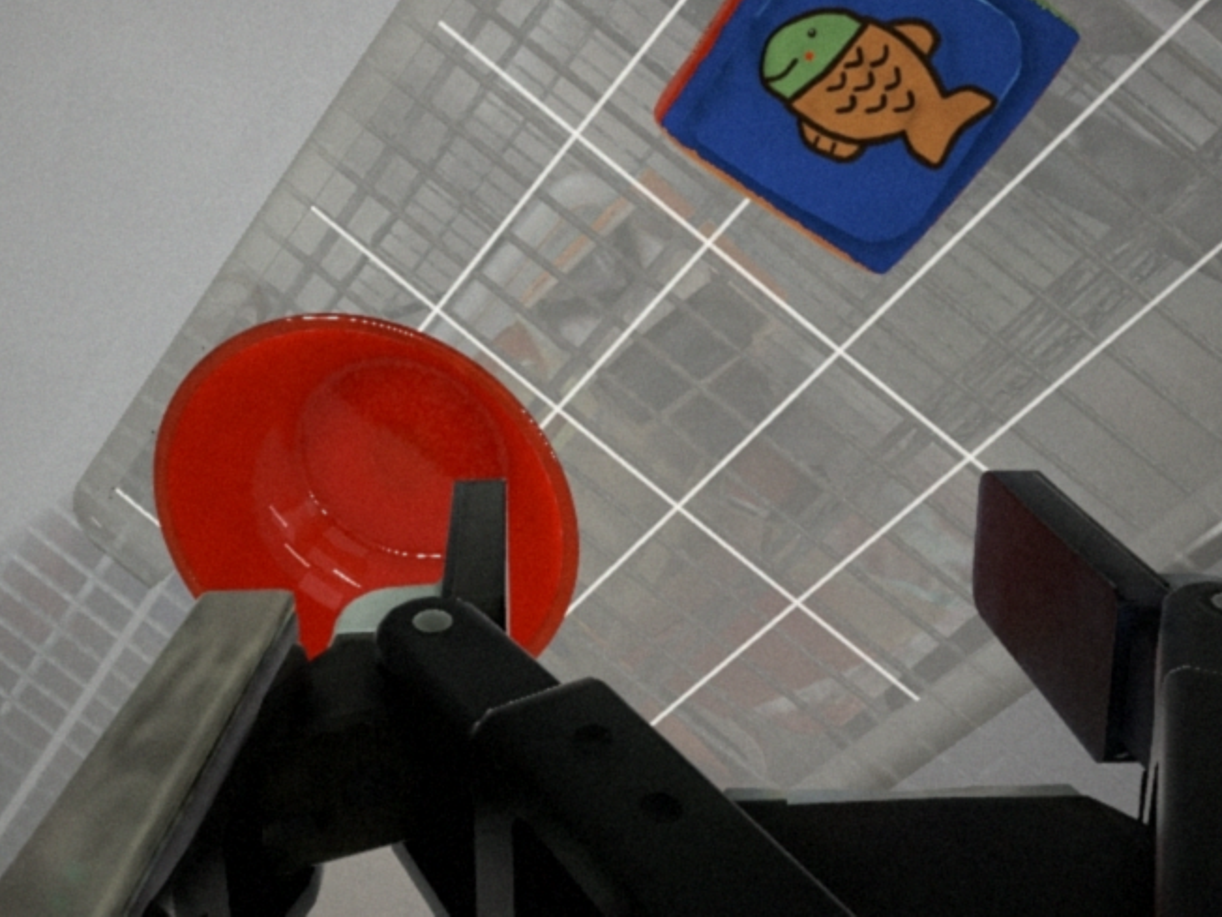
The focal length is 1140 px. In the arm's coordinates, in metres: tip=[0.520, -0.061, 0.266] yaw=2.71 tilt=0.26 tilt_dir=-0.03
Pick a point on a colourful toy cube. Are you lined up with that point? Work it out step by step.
Colourful toy cube: pixel (855, 74)
Where the gripper would land: (770, 165)
Error right in the picture ≈ 0.021 m
Error up in the picture ≈ 0.043 m
Picture right, in the arm's axes = (cos(yaw), sin(yaw)) = (cos(2.71), sin(2.71)) = (-0.908, 0.418)
Picture up, in the arm's axes = (-sin(yaw), cos(yaw)) = (-0.418, -0.908)
Move = error right × picture right + error up × picture up = 0.021 × (-0.908, 0.418) + 0.043 × (-0.418, -0.908) = (-0.037, -0.030) m
Target = tip + move = (0.520, -0.061) + (-0.037, -0.030) = (0.483, -0.091) m
Distance to move = √((-0.037)² + (-0.030)²) = 0.048 m
Lined up (within 0.02 m)? 0.048 ≥ 0.02, so no
